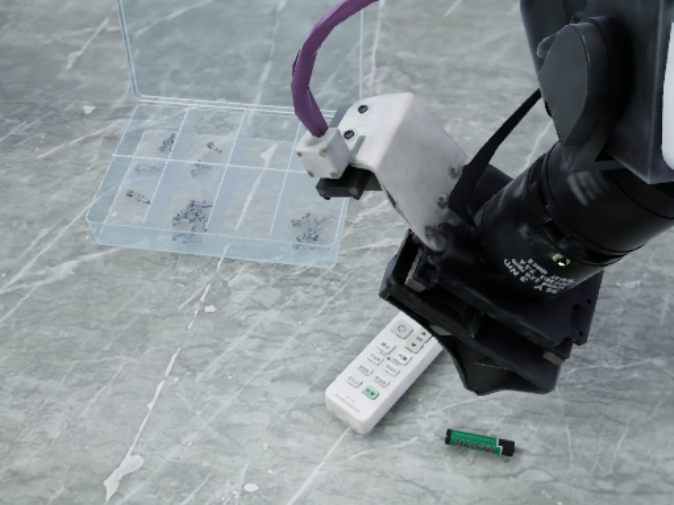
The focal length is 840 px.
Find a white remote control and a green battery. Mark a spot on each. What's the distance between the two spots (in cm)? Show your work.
White remote control: at (381, 380), depth ≈ 54.6 cm
Green battery: at (481, 441), depth ≈ 52.9 cm
Gap in the image plane ≈ 7.2 cm
Depth gap = 54.6 - 52.9 = 1.7 cm
Straight-line distance = √(gap in the image plane² + depth gap²) = √(7.2² + 1.7²) = 7.4 cm
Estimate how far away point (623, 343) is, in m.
0.583
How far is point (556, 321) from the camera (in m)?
0.401
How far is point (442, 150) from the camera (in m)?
0.414
